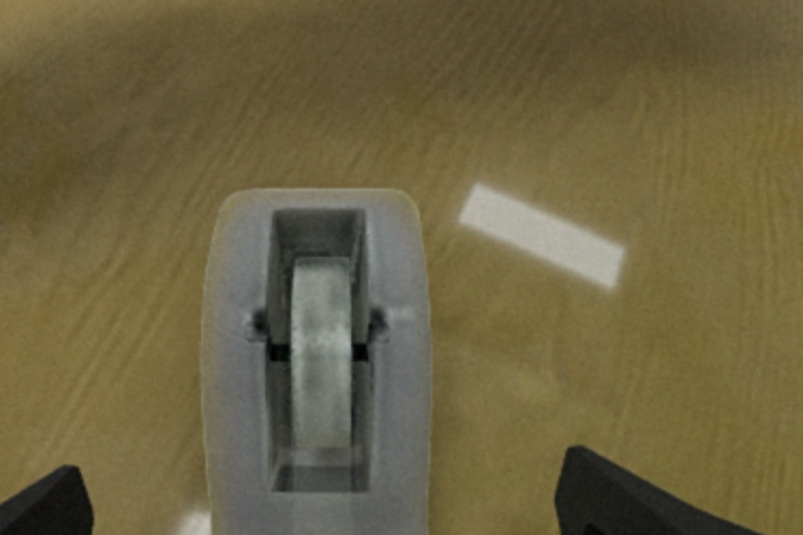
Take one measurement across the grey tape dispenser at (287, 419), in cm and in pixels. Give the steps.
Real size ~ 5.1 cm
Endpoints: (203, 419), (430, 419)
Apparent size = 430 - 203 = 227 px
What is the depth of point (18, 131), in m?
0.23
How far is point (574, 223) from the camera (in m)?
0.21
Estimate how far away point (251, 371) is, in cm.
13.6
